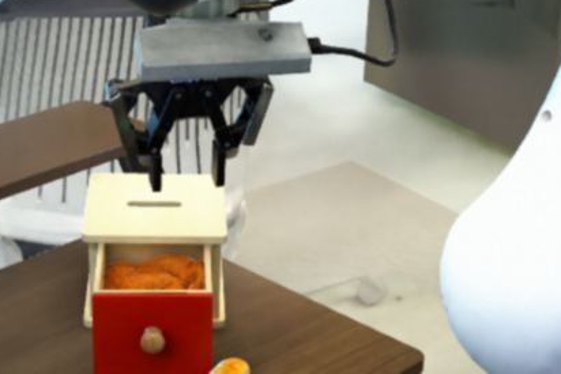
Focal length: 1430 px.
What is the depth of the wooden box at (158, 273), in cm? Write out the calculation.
True span ≈ 13.5 cm
Endpoints: (90, 273), (221, 273)
Apparent span = 221 - 90 = 131 px
Distance from the camera = focal length × true span / apparent span = 1430 × 13.5 / 131 = 147.4 cm
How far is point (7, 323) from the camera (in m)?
1.485
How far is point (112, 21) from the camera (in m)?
2.011
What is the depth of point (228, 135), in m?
1.215
